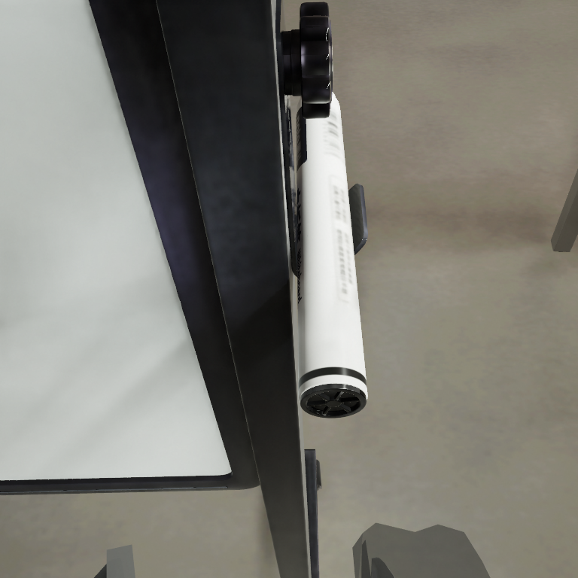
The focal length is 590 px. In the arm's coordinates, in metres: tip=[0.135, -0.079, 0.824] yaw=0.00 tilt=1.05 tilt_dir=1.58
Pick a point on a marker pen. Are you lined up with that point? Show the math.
Marker pen: pixel (319, 248)
Going straight down, the gripper lands: below the image
Offset right in the image ≈ 0.015 m
Offset up in the image ≈ 0.080 m
Image right, in the arm's axes = (cos(yaw), sin(yaw)) = (cos(0.00), sin(0.00)) = (1.000, 0.000)
Image up, in the arm's axes = (-sin(yaw), cos(yaw)) = (0.000, 1.000)
Move = offset right · image right + offset up · image up = 0.015 · (1.000, 0.000) + 0.080 · (0.000, 1.000) = (0.015, 0.080) m
Goal = tip + move = (0.135, -0.079) + (0.015, 0.080) = (0.150, 0.001) m
Distance to move = √(0.015² + 0.080²) = 0.081 m
Lined up (within 0.02 m)? 0.081 ≥ 0.02, so no
